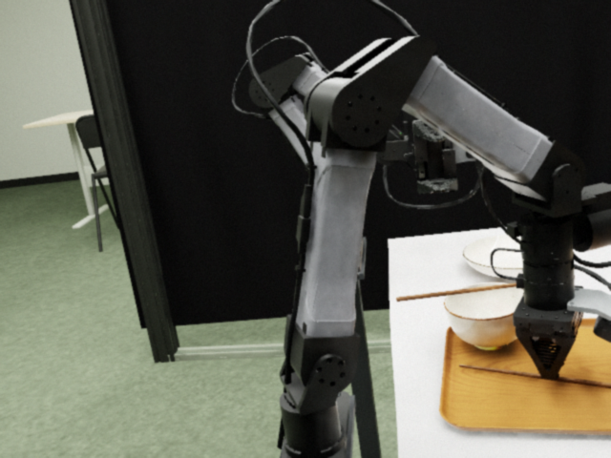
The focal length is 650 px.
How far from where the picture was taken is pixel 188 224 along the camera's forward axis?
228.3 cm

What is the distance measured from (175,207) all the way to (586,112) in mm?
1391

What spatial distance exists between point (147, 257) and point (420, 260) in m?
1.274

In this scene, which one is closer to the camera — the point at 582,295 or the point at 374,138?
the point at 374,138

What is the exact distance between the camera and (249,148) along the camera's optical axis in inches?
86.50

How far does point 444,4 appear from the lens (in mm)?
2007

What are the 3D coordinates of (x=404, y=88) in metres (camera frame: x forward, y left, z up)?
(0.611, -0.093, 0.133)

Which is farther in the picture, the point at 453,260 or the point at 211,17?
the point at 211,17

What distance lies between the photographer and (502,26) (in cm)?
203.6

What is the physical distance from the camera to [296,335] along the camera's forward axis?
0.682m

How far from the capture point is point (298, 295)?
2.220 feet

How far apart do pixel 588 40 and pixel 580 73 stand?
0.105 m

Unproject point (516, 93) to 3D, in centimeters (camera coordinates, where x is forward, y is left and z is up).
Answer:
(207.2, -67.2, 43.5)

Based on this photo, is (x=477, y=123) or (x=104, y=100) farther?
(x=104, y=100)

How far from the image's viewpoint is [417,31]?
2.047 metres

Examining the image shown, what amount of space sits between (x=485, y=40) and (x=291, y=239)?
2.972 feet

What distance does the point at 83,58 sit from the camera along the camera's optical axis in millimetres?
2158
